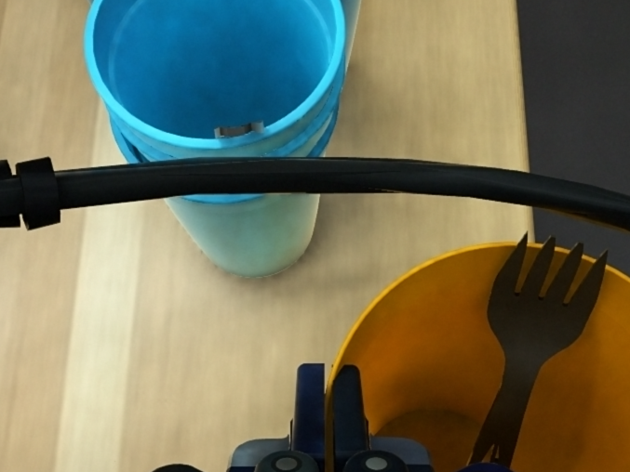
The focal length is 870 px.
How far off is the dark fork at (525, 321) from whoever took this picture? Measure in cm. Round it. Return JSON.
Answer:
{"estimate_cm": 23}
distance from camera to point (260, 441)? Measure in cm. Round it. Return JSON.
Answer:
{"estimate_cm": 18}
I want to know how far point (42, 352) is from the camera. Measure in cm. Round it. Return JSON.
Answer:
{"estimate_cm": 38}
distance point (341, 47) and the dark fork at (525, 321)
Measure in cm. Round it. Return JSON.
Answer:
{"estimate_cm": 9}
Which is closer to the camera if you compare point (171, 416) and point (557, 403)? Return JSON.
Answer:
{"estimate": "point (557, 403)"}
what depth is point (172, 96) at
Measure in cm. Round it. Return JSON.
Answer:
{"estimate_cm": 32}
